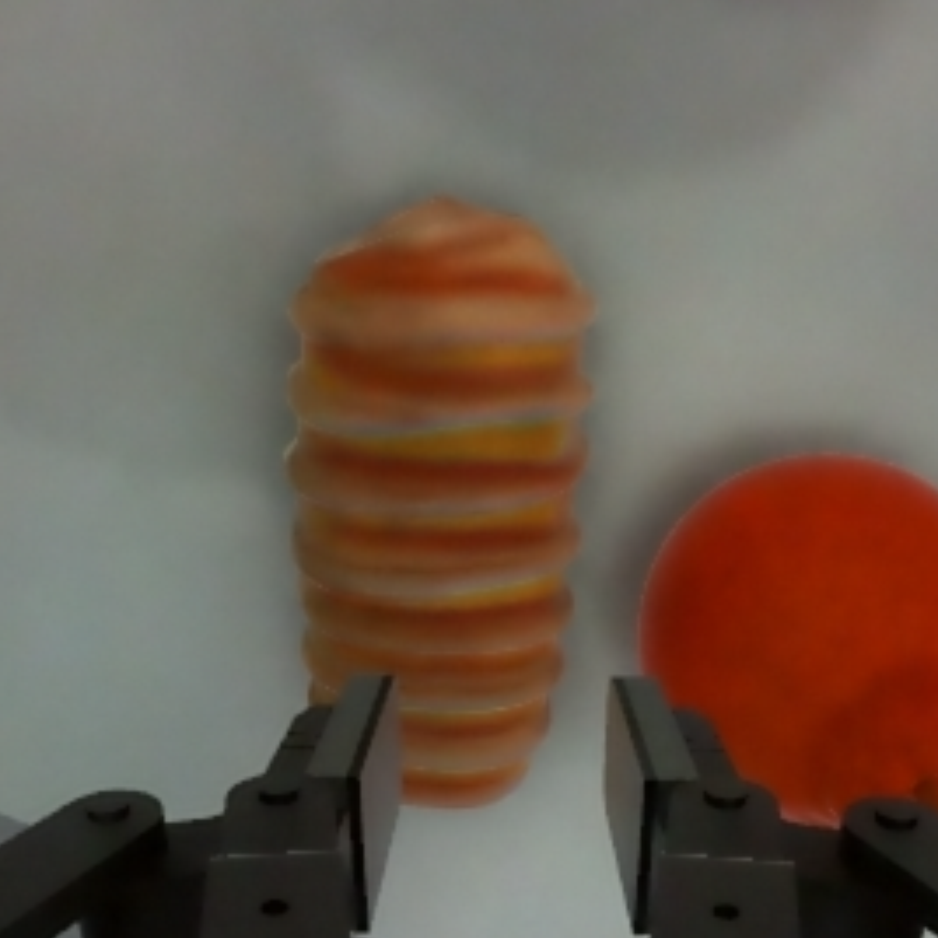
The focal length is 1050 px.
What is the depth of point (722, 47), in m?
0.191
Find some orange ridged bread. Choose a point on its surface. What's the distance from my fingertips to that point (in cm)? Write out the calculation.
Where the fingertips would meet: at (503, 752), depth ~ 15.2 cm
Orange ridged bread: at (425, 551), depth ~ 20.9 cm
Ahead = object depth - fingertip depth = 20.9 - 15.2 = 5.7 cm
Right of the fingertips ~ -1.7 cm
Down from the fingertips ~ -3.2 cm
Total distance = sqrt(ahead**2 + right**2 + down**2) = sqrt(5.7**2 + (-1.7)**2 + (-3.2)**2) = 6.8 cm
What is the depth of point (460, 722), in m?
0.232
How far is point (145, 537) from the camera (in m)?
0.249
